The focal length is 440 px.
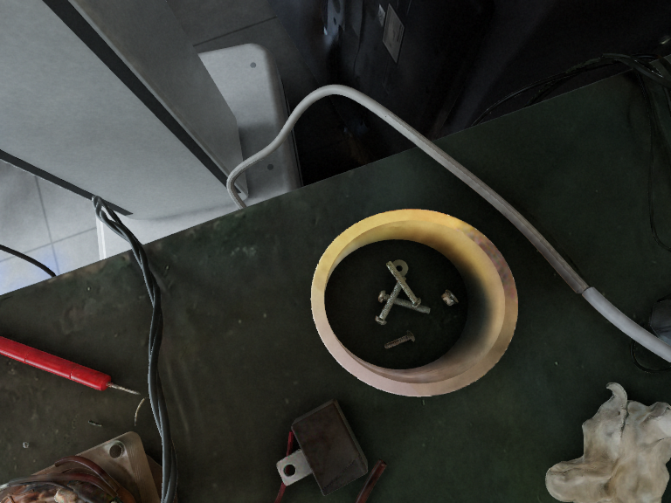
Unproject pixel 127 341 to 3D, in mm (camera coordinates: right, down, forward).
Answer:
(-117, 51, 245)

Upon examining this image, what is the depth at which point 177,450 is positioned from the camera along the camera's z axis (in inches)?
9.24

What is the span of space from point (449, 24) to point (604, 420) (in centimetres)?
54.9

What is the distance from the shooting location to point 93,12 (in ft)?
1.071

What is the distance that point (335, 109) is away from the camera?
1139 millimetres

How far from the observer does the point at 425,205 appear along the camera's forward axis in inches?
9.82

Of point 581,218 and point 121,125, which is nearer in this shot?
point 581,218

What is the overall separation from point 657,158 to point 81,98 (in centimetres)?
46.9

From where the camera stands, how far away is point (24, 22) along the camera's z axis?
318 mm

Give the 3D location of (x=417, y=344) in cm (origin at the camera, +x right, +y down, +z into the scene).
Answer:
(4.4, 5.1, 23.7)

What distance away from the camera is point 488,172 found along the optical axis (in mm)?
251

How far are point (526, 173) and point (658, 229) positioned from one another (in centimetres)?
7.7

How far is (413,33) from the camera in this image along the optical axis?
2.206 feet

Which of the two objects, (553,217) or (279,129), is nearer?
(553,217)

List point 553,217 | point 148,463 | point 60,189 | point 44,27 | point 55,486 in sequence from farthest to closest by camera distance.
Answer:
point 60,189 > point 44,27 > point 553,217 > point 148,463 > point 55,486

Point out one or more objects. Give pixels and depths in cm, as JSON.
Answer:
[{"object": "masking tape roll", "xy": [494, 295], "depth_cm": 20.2}, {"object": "red test probe", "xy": [95, 376], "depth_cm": 23.5}, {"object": "dark capacitor", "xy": [334, 446], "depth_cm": 21.4}, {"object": "silver screw", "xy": [392, 269], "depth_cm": 23.1}]

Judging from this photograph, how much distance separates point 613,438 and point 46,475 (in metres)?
0.244

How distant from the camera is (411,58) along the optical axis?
0.710 metres
